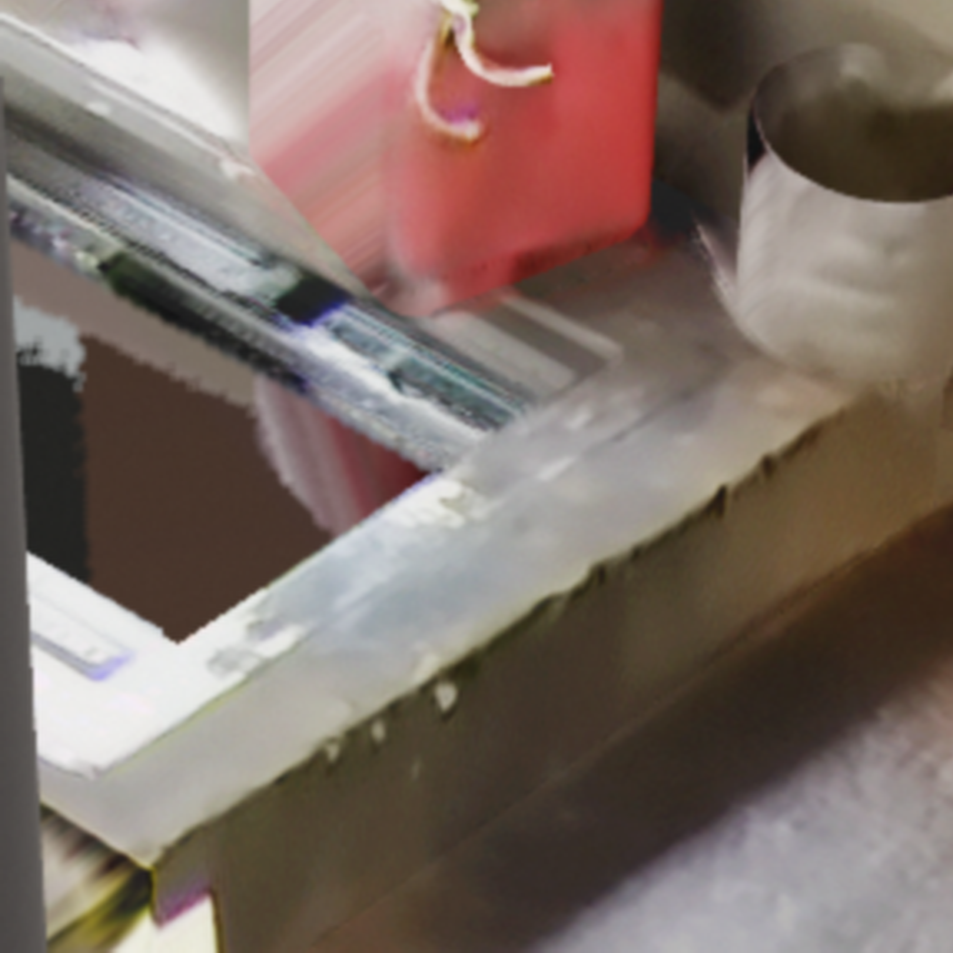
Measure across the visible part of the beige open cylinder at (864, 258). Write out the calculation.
Actual size ≈ 21.2 cm
Edges: (851, 377), (888, 47)
Size in the image = √((888 − 851)² + (377 − 47)²) = 332 px
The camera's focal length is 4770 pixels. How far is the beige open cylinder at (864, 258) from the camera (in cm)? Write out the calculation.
Depth = focal length × actual size / size in the image = 4770 × 21.2 / 332 = 304.6 cm
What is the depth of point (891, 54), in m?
2.931
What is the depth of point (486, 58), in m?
2.808
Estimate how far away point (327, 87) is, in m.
2.883
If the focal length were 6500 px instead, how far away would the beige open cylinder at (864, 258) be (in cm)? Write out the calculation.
Depth = focal length × actual size / size in the image = 6500 × 21.2 / 332 = 415.1 cm
